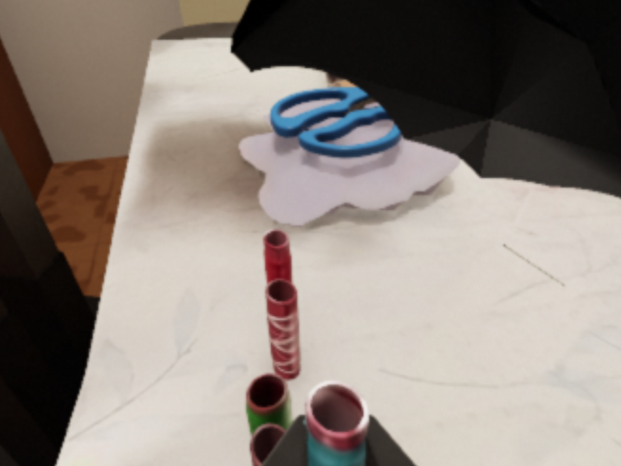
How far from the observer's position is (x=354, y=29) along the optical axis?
0.017 m

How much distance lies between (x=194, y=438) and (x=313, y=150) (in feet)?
0.638

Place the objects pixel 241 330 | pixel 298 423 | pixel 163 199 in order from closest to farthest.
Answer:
1. pixel 298 423
2. pixel 241 330
3. pixel 163 199

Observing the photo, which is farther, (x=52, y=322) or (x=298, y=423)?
(x=52, y=322)

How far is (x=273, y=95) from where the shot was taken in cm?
50.9

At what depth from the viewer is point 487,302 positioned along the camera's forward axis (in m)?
0.267

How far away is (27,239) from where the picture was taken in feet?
1.647

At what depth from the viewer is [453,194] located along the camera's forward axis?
0.356 metres

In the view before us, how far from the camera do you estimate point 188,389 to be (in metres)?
0.226

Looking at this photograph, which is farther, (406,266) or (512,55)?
(406,266)

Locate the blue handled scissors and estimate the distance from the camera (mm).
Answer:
(351,118), 340 mm

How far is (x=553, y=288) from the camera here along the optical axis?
27.5 centimetres

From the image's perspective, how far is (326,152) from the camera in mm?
313

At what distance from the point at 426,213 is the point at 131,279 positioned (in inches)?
8.24

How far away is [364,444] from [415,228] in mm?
236

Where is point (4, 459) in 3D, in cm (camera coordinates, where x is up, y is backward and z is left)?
(-34.9, -71.3, 47.0)

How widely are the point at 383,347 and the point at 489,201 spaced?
0.551 ft

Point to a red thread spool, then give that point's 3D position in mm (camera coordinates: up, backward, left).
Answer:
[277, 262], at (-15, -224, 16)

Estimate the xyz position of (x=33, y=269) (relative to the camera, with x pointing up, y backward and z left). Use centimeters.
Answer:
(-4.1, -51.4, 30.7)
